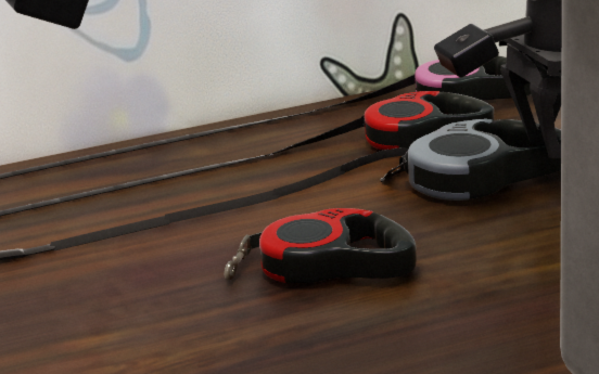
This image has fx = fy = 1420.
Q: How long would a straight line from the red retractable leash at (328,231) to the grey retractable leash at (494,160) be?
A: Around 0.19 metres, point to point.
Q: What distance separates pixel (508,246) from pixel (506,203)?
A: 0.09 metres
Q: Which is nearer to the camera, would you say: pixel (348,300) or pixel (317,198)?
A: Closer: pixel (348,300)
